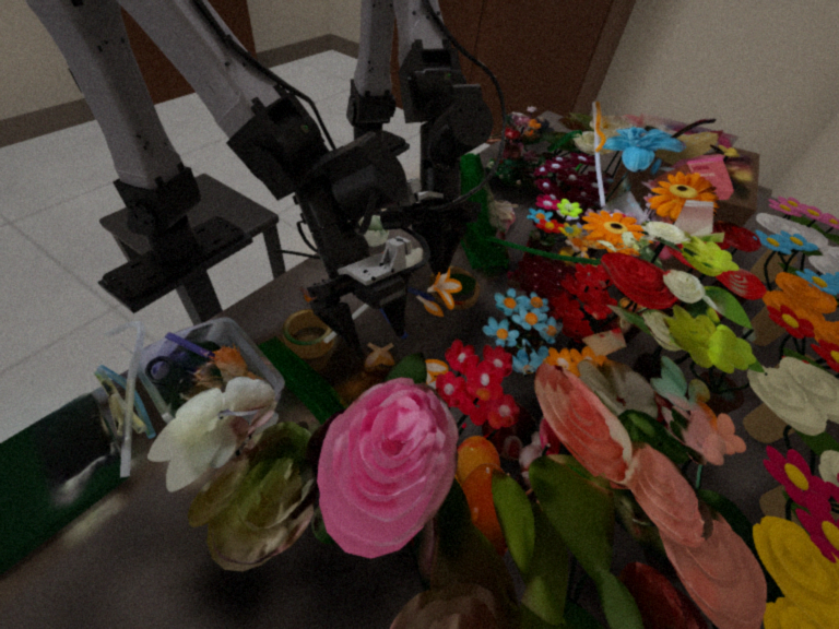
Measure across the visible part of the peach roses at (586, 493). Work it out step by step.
Physical size ≈ 14.2 cm
Edge pixels: (518, 571), (632, 442)
Apparent size = √((632 − 518)² + (571 − 442)²) = 172 px
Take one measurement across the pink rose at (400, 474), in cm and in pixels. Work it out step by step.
Physical size ≈ 10.6 cm
Edge pixels: (319, 487), (457, 466)
Apparent size = √((457 − 319)² + (487 − 466)²) = 140 px
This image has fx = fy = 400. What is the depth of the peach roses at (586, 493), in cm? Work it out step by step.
Distance = focal length × physical size ÷ apparent size = 400 × 14.2 ÷ 172 = 33.0 cm
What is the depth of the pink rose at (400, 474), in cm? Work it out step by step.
Distance = focal length × physical size ÷ apparent size = 400 × 10.6 ÷ 140 = 30.3 cm
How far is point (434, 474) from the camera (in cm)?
31.3
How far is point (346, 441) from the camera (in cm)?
32.3
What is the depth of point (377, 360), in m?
0.561
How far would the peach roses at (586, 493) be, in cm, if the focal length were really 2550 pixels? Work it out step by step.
Distance = focal length × physical size ÷ apparent size = 2550 × 14.2 ÷ 172 = 210.5 cm
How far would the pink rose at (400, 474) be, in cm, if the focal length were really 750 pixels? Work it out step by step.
Distance = focal length × physical size ÷ apparent size = 750 × 10.6 ÷ 140 = 56.8 cm
